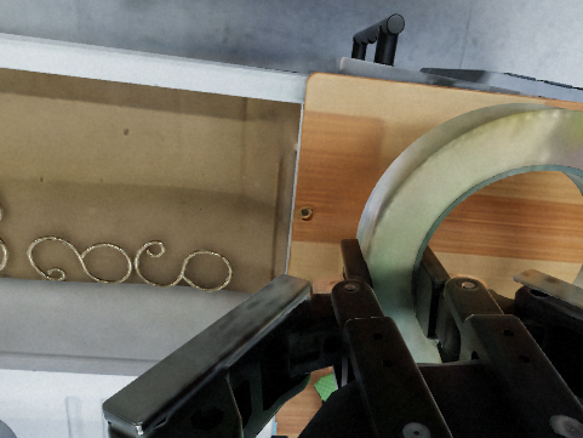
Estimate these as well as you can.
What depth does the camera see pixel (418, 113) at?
0.190 meters

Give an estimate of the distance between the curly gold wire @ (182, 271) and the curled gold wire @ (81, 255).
0.069 meters

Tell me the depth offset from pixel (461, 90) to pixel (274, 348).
-0.070 meters

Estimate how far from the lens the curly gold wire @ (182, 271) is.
0.325 meters

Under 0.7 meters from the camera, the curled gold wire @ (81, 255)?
yes

